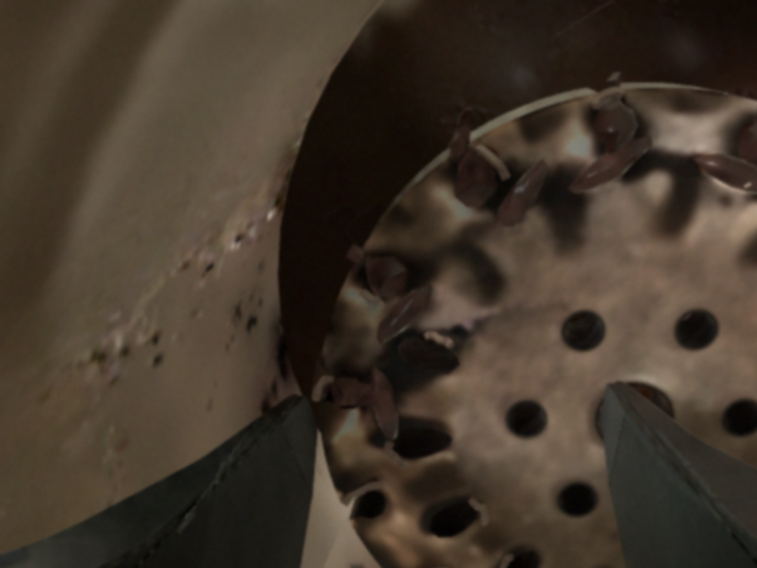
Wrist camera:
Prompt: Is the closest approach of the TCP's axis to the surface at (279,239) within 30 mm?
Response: no

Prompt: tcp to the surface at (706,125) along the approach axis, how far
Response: 26 mm

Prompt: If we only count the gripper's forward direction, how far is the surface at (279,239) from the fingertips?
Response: 69 mm

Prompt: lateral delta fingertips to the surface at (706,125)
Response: right 41 mm

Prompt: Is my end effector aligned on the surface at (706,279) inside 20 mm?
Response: no

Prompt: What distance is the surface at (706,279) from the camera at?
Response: 143 mm

